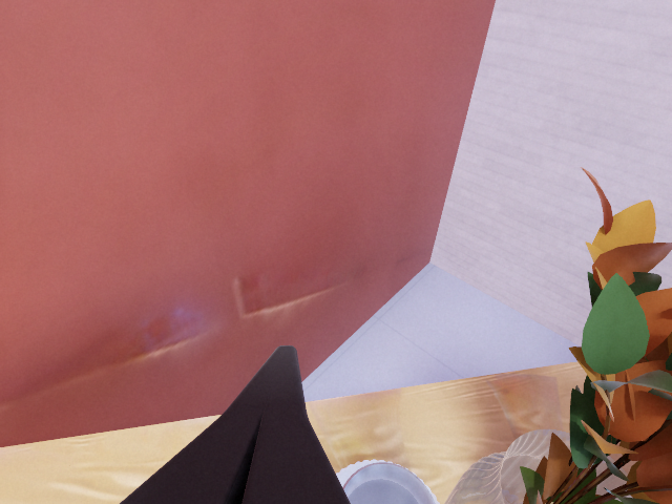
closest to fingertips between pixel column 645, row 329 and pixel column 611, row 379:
Pixel column 645, row 329
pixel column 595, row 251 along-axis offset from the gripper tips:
0.107 m
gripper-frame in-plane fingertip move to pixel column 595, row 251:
0.156 m right, then 0.025 m down
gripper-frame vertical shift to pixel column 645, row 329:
0.031 m down
